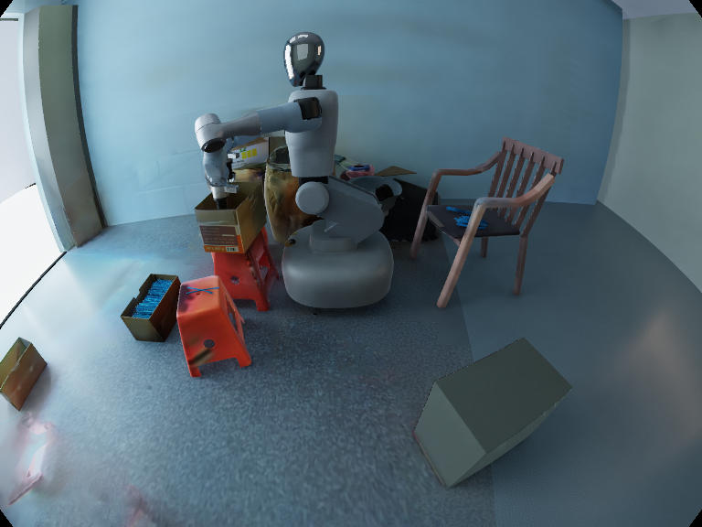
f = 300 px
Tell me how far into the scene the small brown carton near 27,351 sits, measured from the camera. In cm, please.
81 centimetres

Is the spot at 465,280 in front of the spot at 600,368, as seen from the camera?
No

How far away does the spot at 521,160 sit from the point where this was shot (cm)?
138 centimetres

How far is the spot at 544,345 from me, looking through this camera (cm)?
122 centimetres

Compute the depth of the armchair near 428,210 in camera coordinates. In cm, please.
156 centimetres

